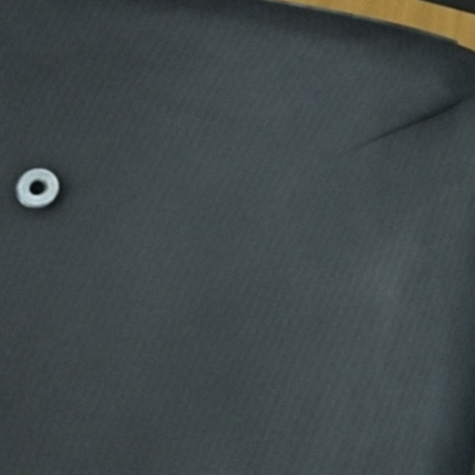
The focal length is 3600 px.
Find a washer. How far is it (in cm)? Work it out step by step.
Position in the image: (53, 188)
Edge pixels: (17, 198), (57, 178)
Size in the image = √((57 - 17)² + (198 - 178)²) = 45 px
Actual size ≈ 2.0 cm
Depth = focal length · actual size / size in the image = 3600 · 2.0 / 45 = 160.0 cm
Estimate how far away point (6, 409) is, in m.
1.57
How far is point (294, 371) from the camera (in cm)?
157.8
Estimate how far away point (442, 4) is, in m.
1.69
